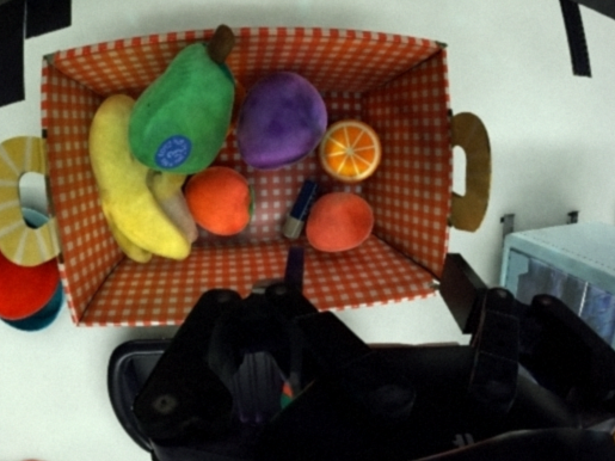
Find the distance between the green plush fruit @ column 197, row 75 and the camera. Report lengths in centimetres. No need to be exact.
16 centimetres
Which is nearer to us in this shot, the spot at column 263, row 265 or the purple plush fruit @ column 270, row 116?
the purple plush fruit @ column 270, row 116
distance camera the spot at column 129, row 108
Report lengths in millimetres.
216 millimetres
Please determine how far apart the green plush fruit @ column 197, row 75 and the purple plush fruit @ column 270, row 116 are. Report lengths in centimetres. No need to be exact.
6 centimetres
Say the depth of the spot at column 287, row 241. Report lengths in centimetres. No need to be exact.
31 centimetres
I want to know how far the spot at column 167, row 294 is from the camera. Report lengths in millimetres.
235 millimetres
